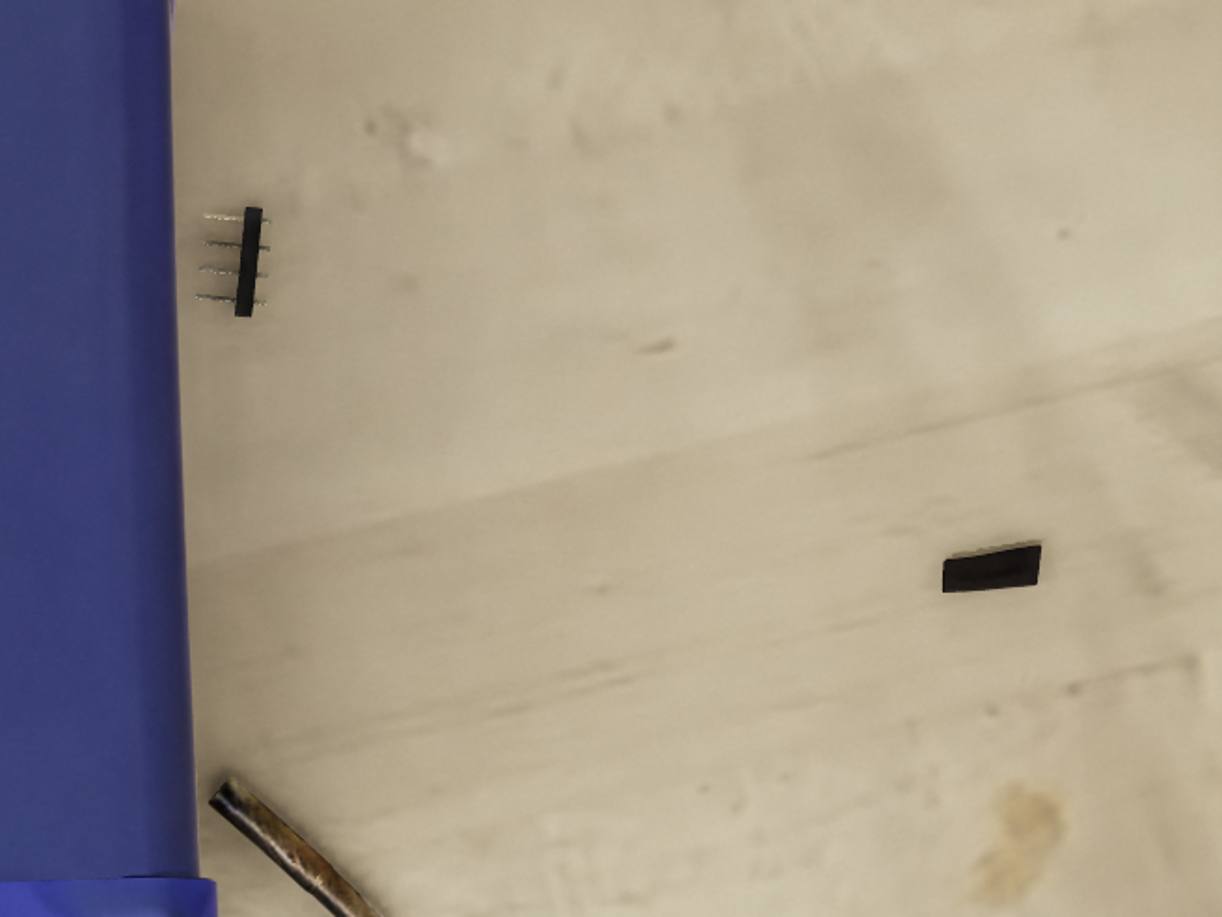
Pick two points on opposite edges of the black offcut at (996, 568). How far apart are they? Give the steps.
Real size ≈ 1.4 cm
Edges: (942, 574), (1039, 565)
Apparent size = √((1039 − 942)² + (574 − 565)²) = 97 px
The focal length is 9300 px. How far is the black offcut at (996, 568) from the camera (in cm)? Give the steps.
Distance from the camera = focal length × real size ÷ apparent size = 9300 × 1.4 ÷ 97 = 134.2 cm
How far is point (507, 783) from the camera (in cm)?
133.1
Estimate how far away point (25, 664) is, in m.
1.19
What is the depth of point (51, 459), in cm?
119.4
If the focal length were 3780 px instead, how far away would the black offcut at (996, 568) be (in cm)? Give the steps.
Distance from the camera = focal length × real size ÷ apparent size = 3780 × 1.4 ÷ 97 = 54.6 cm
